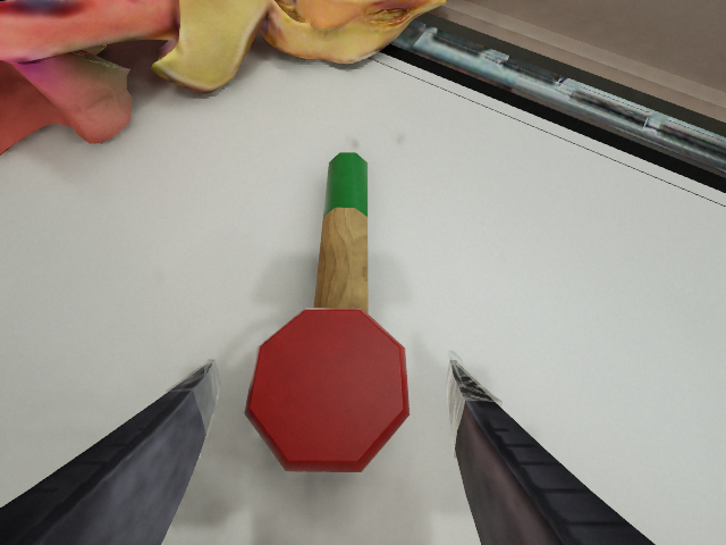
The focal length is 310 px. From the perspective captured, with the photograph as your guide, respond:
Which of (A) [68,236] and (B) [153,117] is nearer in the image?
(A) [68,236]

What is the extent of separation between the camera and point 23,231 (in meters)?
0.179

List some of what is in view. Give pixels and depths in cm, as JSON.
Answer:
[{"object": "mallet", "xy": [309, 420], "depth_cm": 7.6}, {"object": "wooden toy", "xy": [337, 290], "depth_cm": 12.4}]

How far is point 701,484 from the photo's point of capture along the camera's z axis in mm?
135

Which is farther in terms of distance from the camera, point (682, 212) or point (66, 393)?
point (682, 212)

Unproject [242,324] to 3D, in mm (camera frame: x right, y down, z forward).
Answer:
(-62, 26, 160)

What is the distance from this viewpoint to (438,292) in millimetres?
166

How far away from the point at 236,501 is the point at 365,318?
108 mm

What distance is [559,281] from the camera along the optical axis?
0.169m

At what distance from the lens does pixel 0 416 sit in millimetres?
144

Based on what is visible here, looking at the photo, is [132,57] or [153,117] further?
[132,57]

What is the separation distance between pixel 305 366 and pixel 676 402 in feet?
0.583

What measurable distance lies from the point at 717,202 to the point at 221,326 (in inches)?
11.49

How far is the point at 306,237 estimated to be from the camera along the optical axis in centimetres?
17.8

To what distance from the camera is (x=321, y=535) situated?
0.128 m

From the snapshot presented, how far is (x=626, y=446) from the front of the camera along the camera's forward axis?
5.52 inches

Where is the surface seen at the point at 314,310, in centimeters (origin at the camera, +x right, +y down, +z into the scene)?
(-1.4, 1.1, 9.2)

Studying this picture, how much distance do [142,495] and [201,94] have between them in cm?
23.8
